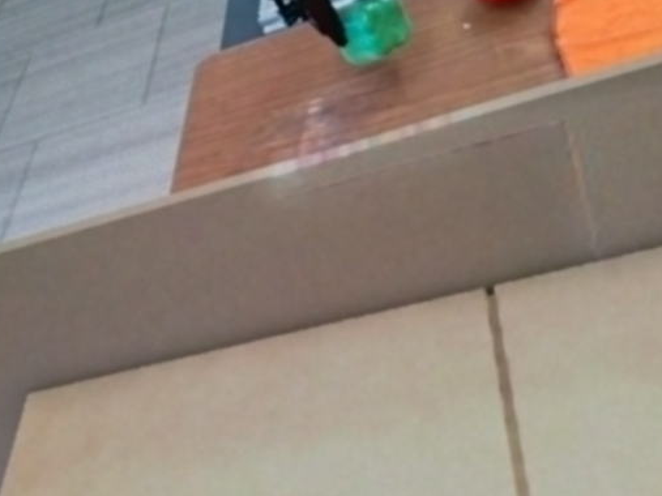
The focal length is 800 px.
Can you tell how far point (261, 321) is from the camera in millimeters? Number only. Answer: 386
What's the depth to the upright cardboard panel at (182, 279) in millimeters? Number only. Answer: 354
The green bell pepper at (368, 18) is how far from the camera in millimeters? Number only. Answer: 531
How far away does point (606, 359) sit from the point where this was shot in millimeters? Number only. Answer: 322
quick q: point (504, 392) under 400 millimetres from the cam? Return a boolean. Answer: true
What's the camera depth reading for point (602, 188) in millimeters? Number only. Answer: 312
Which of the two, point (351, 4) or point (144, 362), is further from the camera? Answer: point (351, 4)
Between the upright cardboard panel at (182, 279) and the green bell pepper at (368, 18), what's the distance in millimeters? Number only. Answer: 258
